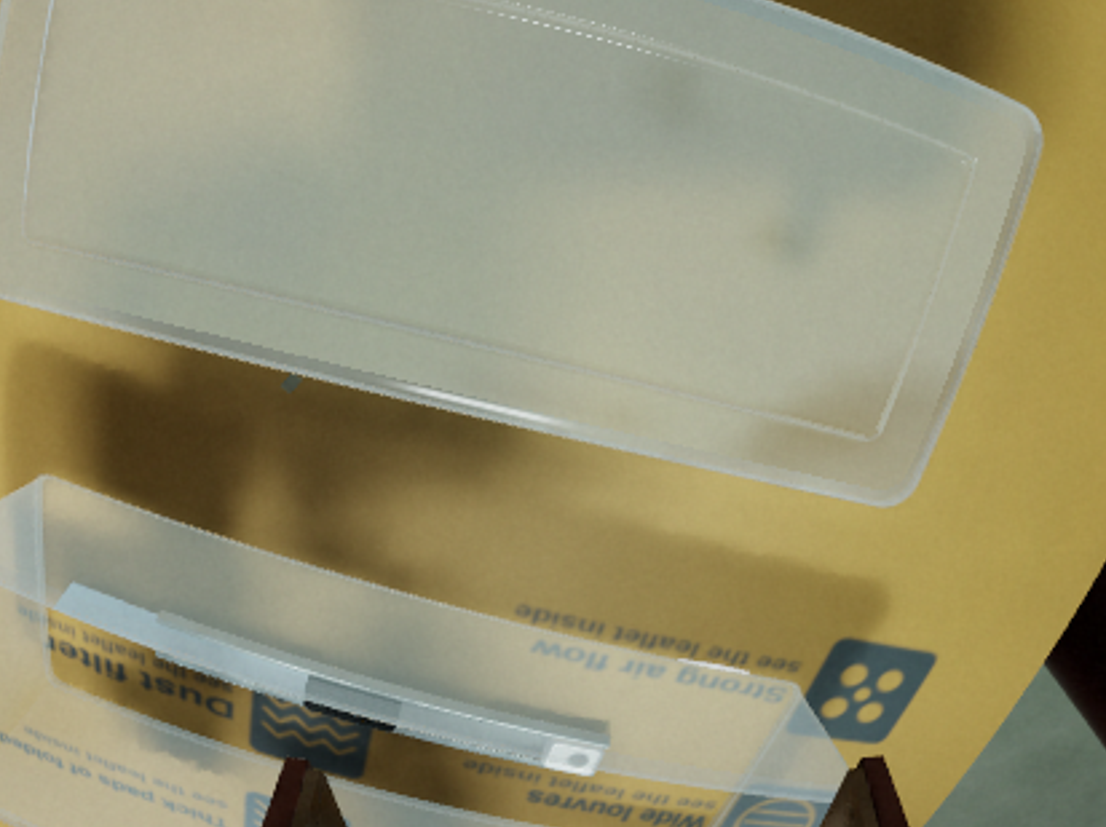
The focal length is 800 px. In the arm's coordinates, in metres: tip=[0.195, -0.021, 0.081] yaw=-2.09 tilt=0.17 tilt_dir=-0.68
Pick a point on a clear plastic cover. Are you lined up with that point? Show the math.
Clear plastic cover: at (606, 266)
Where the gripper would land: (570, 468)
Error right in the picture ≈ 0.009 m
Error up in the picture ≈ 0.057 m
Picture right, in the arm's axes = (cos(yaw), sin(yaw)) = (cos(-2.09), sin(-2.09)) = (-0.496, -0.868)
Picture up, in the arm's axes = (-sin(yaw), cos(yaw)) = (0.868, -0.496)
Move = error right × picture right + error up × picture up = 0.009 × (-0.496, -0.868) + 0.057 × (0.868, -0.496) = (0.045, -0.036) m
Target = tip + move = (0.195, -0.021) + (0.045, -0.036) = (0.240, -0.057) m
Distance to move = √(0.045² + (-0.036)²) = 0.058 m
Lined up (within 0.02 m)? 0.058 ≥ 0.02, so no
